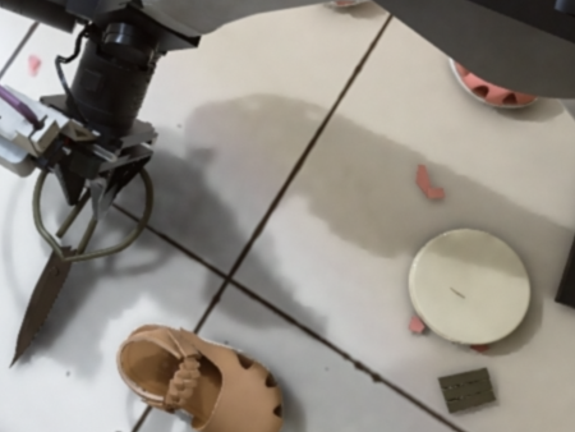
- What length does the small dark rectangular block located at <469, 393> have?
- 0.039 metres.
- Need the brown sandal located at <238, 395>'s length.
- 0.143 metres.
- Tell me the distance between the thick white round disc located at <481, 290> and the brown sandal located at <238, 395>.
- 0.214 metres.
